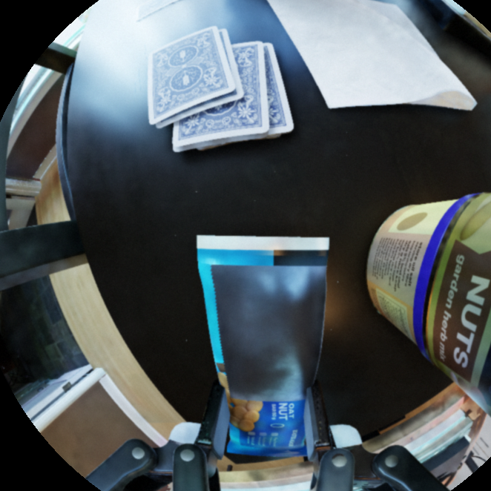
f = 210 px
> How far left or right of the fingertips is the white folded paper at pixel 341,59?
Right by 2.2 inches
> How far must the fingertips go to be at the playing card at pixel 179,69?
About 8.4 inches
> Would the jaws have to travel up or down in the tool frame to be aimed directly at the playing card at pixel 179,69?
Up
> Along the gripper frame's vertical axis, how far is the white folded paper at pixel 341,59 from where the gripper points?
Up by 8.0 inches
